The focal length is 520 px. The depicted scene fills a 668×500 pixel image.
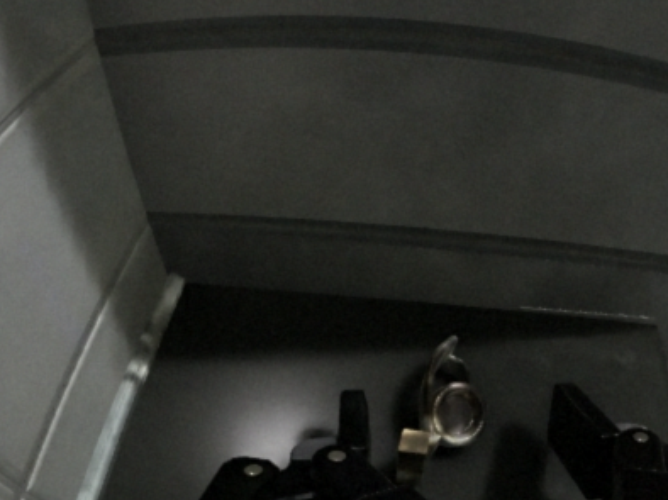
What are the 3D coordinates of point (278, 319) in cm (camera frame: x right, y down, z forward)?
(-2.2, 2.7, 20.2)

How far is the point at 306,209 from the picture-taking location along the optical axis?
18.0 cm

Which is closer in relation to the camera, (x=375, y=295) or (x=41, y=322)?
(x=41, y=322)

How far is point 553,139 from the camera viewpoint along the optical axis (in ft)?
0.48

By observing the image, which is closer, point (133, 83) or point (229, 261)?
point (133, 83)

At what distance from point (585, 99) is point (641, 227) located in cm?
5.8

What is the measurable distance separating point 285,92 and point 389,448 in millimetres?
118

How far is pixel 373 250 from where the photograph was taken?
190 mm

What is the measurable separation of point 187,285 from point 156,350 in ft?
0.11

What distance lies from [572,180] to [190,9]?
127 mm

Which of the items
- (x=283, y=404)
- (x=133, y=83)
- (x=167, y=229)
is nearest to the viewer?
(x=133, y=83)

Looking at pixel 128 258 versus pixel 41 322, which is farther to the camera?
pixel 128 258

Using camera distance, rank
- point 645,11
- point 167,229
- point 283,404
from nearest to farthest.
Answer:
point 645,11 → point 283,404 → point 167,229

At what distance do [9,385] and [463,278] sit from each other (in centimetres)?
15.8

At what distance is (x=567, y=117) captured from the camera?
14.0cm

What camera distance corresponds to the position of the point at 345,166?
0.17 m

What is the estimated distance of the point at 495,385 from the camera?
177 mm

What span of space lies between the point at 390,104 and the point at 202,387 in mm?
117

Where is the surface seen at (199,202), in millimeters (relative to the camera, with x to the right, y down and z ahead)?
(-49, -18, 183)

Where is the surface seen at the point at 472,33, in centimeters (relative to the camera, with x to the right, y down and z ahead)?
(3.6, -5.9, 12.8)

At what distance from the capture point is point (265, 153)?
16.5cm

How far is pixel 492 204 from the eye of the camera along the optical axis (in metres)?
0.17

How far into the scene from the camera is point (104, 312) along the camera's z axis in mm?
164
